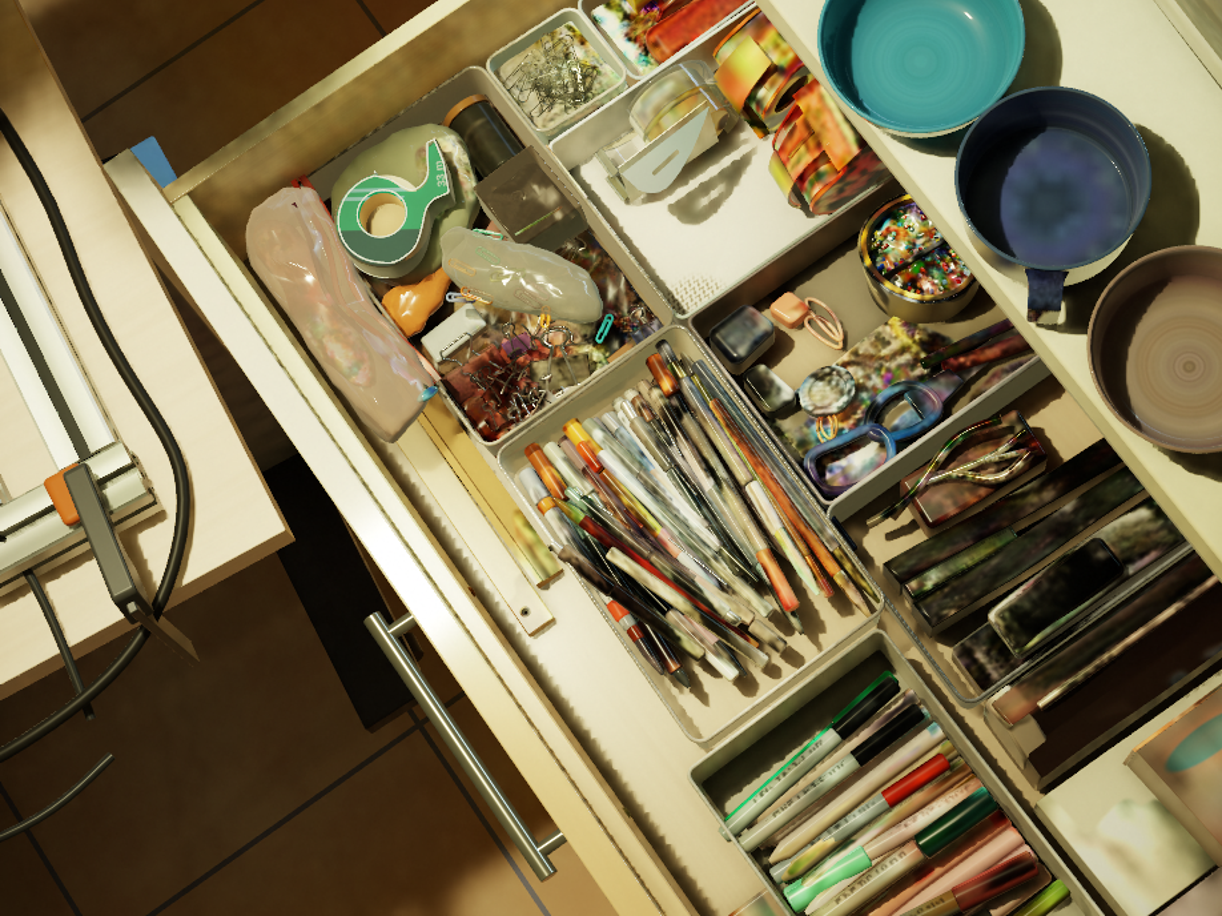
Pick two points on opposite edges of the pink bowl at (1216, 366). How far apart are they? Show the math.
Actual size ≈ 11.8 cm
Edge pixels: (1196, 244), (1196, 454)
Size in pixels = 454 - 244 = 210 px
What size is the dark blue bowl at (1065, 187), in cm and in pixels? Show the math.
Actual size ≈ 11.2 cm
Edge pixels: (982, 258), (1119, 109)
Size in pixels = √((1119 - 982)² + (258 - 109)²) = 202 px
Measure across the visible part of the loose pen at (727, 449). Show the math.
Actual size ≈ 19.1 cm
Edge pixels: (659, 342), (819, 593)
Size in pixels = √((819 - 659)² + (593 - 342)²) = 298 px
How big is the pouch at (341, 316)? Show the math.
Actual size ≈ 17.9 cm
Edge pixels: (264, 200), (413, 422)
Size in pixels = √((413 - 264)² + (422 - 200)²) = 267 px
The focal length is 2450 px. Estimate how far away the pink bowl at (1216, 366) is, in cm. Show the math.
Distance from the camera = focal length · actual size / size in pixels = 2450 · 11.8 / 210 = 137.7 cm
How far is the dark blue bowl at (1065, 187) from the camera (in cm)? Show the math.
Distance from the camera = focal length · actual size / size in pixels = 2450 · 11.2 / 202 = 135.8 cm
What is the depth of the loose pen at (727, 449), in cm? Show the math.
Distance from the camera = focal length · actual size / size in pixels = 2450 · 19.1 / 298 = 157.0 cm
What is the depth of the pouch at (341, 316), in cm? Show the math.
Distance from the camera = focal length · actual size / size in pixels = 2450 · 17.9 / 267 = 164.3 cm
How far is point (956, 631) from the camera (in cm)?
153.8
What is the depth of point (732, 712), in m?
1.537
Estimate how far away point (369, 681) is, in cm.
219.0
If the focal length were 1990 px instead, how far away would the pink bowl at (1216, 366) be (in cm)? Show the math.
Distance from the camera = focal length · actual size / size in pixels = 1990 · 11.8 / 210 = 111.8 cm
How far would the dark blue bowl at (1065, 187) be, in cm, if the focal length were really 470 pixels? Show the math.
Distance from the camera = focal length · actual size / size in pixels = 470 · 11.2 / 202 = 26.1 cm
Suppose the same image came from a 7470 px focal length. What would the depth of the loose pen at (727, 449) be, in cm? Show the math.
Distance from the camera = focal length · actual size / size in pixels = 7470 · 19.1 / 298 = 478.8 cm
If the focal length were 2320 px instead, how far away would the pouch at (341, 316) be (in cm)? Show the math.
Distance from the camera = focal length · actual size / size in pixels = 2320 · 17.9 / 267 = 155.5 cm
